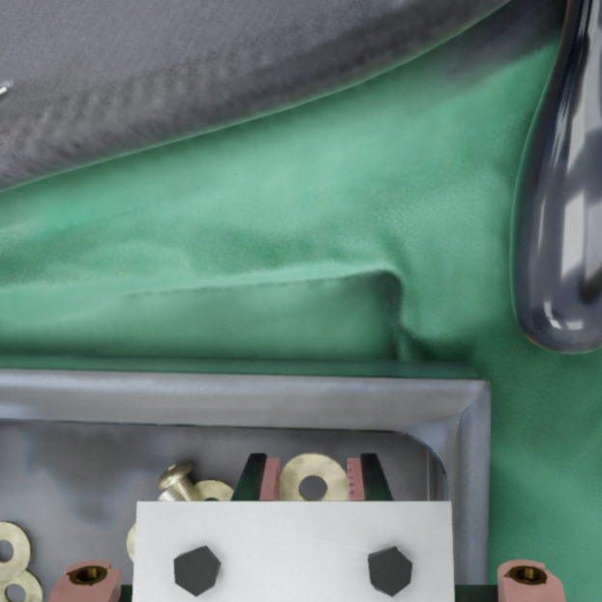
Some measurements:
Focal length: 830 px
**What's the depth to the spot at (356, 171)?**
Roughly 23.2 cm

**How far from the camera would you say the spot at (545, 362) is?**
Roughly 23.0 cm

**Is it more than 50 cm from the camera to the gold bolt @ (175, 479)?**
No

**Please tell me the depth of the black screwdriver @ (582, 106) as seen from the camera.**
Roughly 19.4 cm

